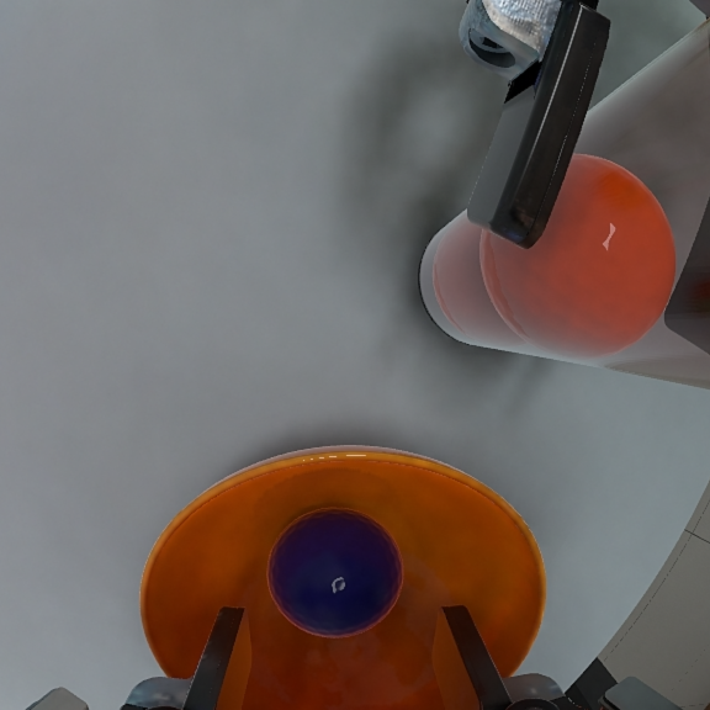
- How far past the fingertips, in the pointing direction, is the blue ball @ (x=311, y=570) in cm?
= 0.9
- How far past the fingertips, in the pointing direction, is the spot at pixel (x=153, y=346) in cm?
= 5.0
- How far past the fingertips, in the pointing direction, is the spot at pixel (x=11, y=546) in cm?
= 5.0
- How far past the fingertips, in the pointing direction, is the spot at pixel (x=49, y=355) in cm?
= 5.0
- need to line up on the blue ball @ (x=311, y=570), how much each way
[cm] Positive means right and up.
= [-0.8, 1.5]
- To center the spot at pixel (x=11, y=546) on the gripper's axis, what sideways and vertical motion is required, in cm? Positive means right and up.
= [-15.6, -2.2]
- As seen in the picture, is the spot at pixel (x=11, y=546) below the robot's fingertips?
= no
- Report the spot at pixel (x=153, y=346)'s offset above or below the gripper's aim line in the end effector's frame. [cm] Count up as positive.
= 7.3
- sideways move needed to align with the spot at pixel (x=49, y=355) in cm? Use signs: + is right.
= -11.3
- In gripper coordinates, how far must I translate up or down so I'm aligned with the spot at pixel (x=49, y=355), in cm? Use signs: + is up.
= 7.0
